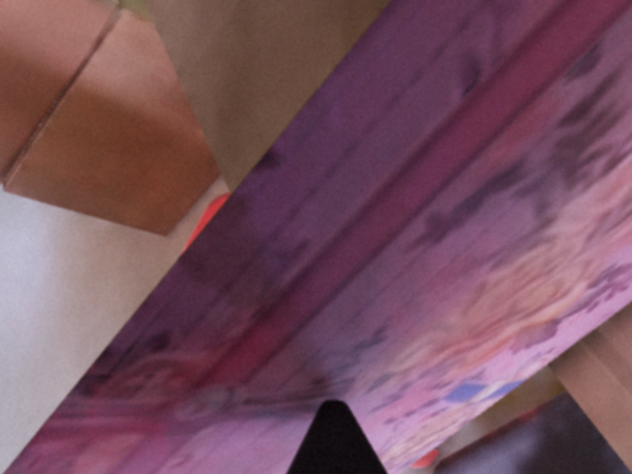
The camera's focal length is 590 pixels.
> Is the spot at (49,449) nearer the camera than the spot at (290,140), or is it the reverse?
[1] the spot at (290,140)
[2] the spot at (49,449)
1
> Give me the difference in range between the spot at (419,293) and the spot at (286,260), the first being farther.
26mm.
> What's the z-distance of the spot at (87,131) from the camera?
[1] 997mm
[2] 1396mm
2
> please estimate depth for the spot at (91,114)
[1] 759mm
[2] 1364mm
2
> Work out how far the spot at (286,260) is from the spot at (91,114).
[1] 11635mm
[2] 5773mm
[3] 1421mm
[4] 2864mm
3
